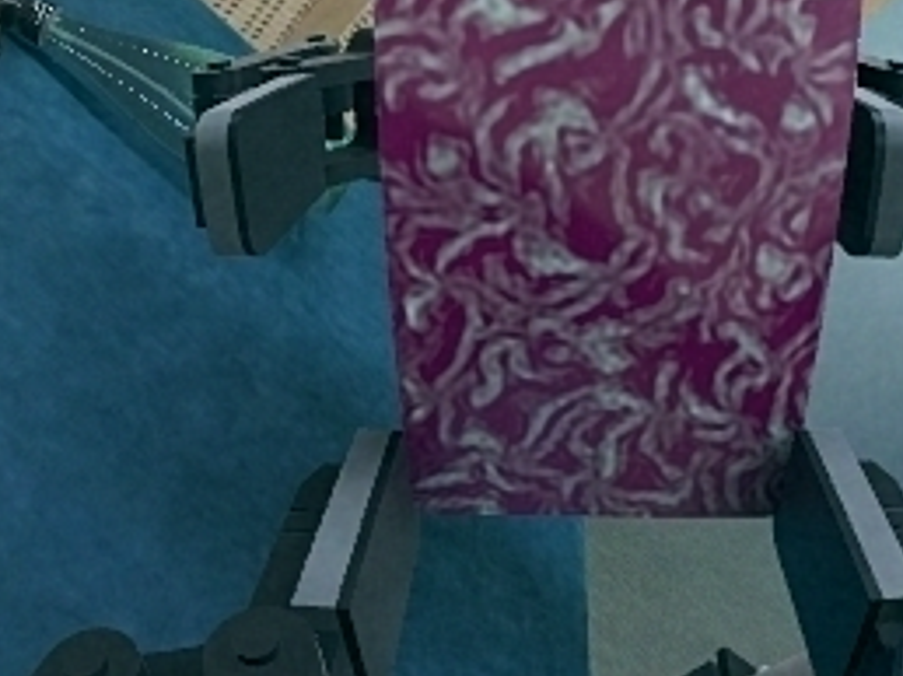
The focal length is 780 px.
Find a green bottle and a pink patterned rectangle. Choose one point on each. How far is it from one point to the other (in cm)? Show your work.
Green bottle: at (152, 68), depth ≈ 43.6 cm
Pink patterned rectangle: at (579, 50), depth ≈ 8.5 cm
Offset in the image plane ≈ 30.1 cm
Depth offset = 43.6 - 8.5 = 35.1 cm
Total distance = √(offset in the image plane² + depth offset²) = √(30.1² + 35.1²) = 46.2 cm
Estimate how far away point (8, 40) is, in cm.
40.2
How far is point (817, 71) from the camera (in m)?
0.086
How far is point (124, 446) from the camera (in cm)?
30.5
